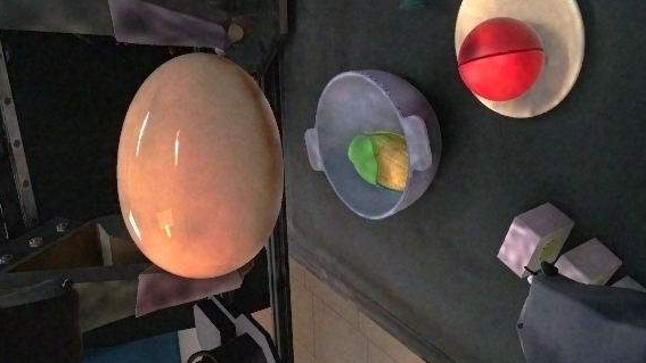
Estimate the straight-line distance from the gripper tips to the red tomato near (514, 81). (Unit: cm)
30.3 cm.
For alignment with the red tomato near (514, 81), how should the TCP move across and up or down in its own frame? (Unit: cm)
Move 11.1 cm to the right and 3.6 cm down.
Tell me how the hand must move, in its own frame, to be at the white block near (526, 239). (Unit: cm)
The TCP reaches the white block near (526, 239) after a tool-frame translation of 12.5 cm to the right, 13.4 cm down and 26.6 cm forward.
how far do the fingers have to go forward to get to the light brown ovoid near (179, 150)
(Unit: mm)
64 mm along the approach axis.
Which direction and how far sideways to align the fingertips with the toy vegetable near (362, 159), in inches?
It's 1.1 in to the right.
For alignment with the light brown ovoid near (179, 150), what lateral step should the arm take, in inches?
That's 1.2 in to the left.
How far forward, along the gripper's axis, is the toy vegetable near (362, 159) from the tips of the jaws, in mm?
380 mm from the fingertips.
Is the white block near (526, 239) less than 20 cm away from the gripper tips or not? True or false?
False
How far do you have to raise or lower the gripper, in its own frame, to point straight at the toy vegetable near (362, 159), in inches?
The up/down move of the end effector in its own frame that lines it up with the toy vegetable near (362, 159) is 4.9 in down.
